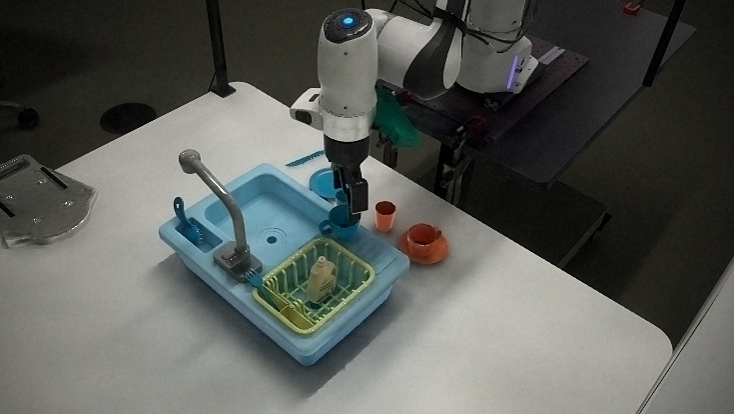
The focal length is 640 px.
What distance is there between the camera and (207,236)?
1.176 metres

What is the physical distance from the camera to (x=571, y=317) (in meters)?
1.173

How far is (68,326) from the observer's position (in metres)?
1.113

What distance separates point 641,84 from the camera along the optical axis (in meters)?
1.548

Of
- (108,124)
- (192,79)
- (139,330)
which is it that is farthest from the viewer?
(192,79)

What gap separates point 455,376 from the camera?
1074mm

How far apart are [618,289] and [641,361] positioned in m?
1.024

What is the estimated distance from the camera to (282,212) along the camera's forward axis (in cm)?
128.3

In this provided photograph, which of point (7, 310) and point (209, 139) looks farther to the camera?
point (209, 139)

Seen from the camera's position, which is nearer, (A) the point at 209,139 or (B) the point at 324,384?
(B) the point at 324,384

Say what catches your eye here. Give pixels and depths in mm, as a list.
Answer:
- red cup [417, 242]: 1285 mm
- light blue toy sink [236, 247]: 1054 mm
- blue cup [338, 220]: 1165 mm
- grey metal mounting plate [45, 194]: 1317 mm
- blue toy fork [258, 279]: 1061 mm
- yellow toy plate rack [294, 321]: 1060 mm

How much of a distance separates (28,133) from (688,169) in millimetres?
2616

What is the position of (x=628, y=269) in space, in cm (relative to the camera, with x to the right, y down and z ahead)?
(88.0, 21.0, 214.1)

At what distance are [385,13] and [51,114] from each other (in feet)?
6.966

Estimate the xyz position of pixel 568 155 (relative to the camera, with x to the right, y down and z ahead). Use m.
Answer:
(0.421, -0.107, 1.332)

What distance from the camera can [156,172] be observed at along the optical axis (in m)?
1.410

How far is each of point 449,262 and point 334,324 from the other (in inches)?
13.02

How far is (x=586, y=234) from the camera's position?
201.4 cm
